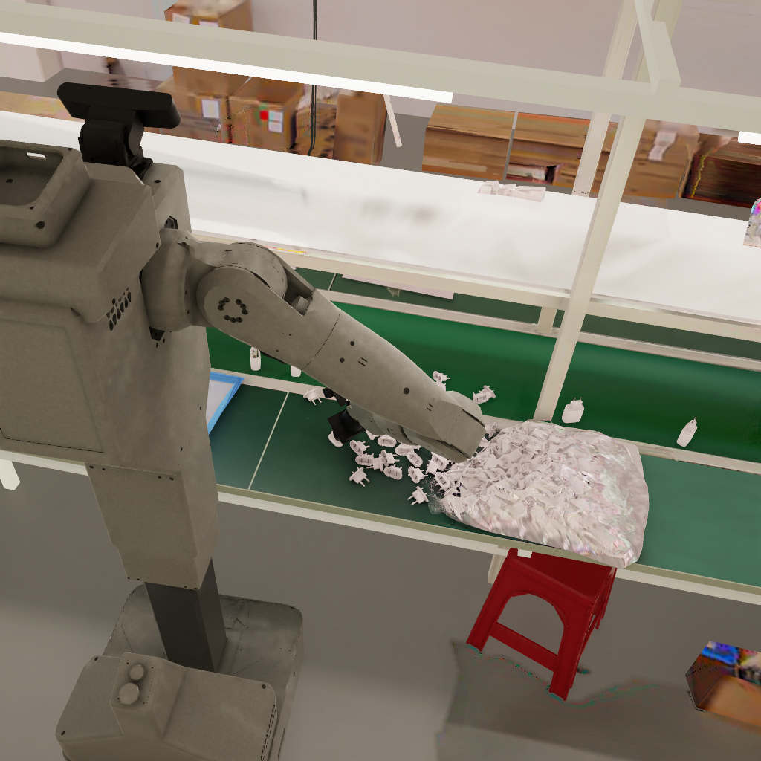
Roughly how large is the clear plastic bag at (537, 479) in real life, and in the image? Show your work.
Actual size ≈ 42.3 cm
Endpoints: (471, 461), (648, 511)
Apparent size = √((648 − 471)² + (511 − 461)²) = 184 px
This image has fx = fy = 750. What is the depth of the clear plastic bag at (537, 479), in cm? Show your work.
Depth = focal length × actual size ÷ apparent size = 750 × 42.3 ÷ 184 = 172.4 cm
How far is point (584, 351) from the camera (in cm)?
225.4
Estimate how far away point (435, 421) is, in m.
1.201
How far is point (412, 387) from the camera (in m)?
1.170
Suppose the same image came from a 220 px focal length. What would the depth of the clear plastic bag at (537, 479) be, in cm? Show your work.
Depth = focal length × actual size ÷ apparent size = 220 × 42.3 ÷ 184 = 50.6 cm
